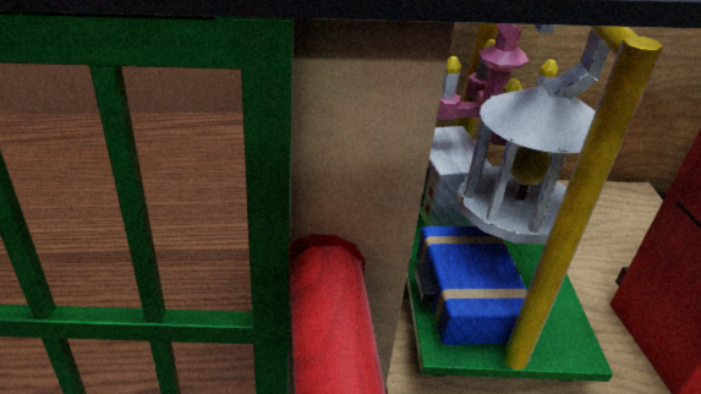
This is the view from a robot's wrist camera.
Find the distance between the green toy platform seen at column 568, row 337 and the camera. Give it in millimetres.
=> 196 mm
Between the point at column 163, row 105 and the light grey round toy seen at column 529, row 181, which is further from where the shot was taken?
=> the point at column 163, row 105
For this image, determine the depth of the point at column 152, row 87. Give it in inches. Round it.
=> 17 in
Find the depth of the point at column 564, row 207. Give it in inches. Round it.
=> 6 in
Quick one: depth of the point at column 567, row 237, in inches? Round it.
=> 6 in
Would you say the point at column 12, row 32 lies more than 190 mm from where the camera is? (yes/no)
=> no
